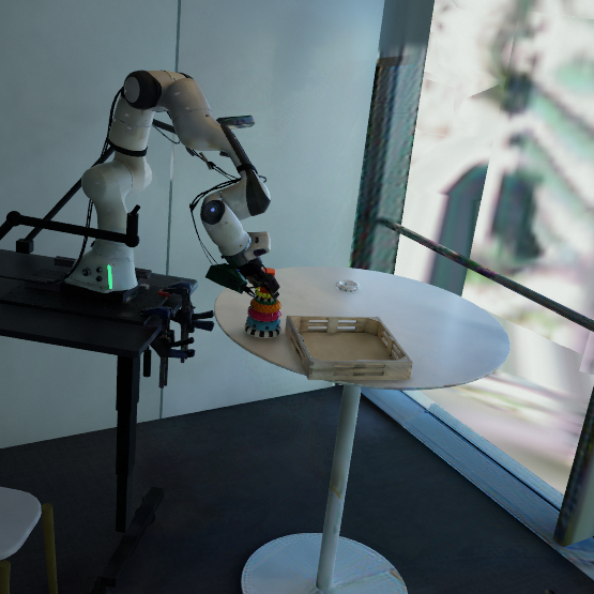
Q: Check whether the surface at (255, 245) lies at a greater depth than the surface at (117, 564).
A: no
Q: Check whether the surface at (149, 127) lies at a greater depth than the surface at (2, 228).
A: yes
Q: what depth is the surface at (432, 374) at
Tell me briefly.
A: That's 7.6 ft.
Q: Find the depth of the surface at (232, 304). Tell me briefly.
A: It's roughly 8.6 ft from the lens.
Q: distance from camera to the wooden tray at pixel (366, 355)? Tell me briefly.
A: About 7.7 ft from the camera.
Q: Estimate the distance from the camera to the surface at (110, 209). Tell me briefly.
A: 8.2 ft, roughly.
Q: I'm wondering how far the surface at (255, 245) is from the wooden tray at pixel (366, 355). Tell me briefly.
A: Just about 1.5 ft.
